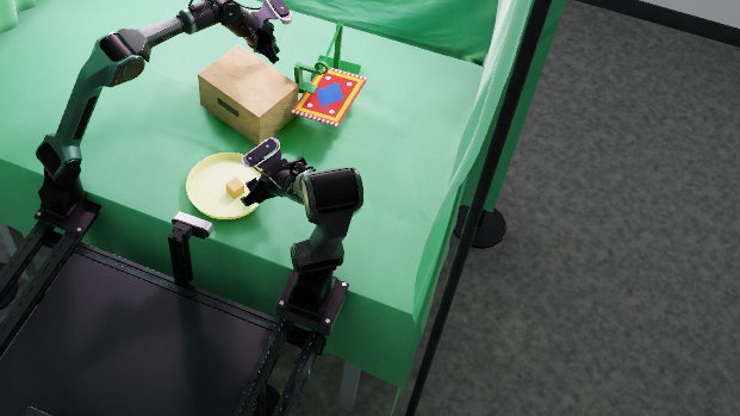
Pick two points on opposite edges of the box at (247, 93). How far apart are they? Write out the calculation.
Real span: about 23.4 cm
Edge pixels: (208, 66), (288, 122)
Span in pixels = sqrt((288 - 208)^2 + (122 - 66)^2) = 98 px
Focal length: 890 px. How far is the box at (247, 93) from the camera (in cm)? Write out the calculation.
Depth = focal length * real span / span in pixels = 890 * 23.4 / 98 = 212.5 cm
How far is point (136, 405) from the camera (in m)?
1.775
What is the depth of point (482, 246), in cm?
284.4
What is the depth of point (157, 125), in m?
2.149
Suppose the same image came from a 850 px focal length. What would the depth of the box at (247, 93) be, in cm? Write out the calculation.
Depth = focal length * real span / span in pixels = 850 * 23.4 / 98 = 203.0 cm
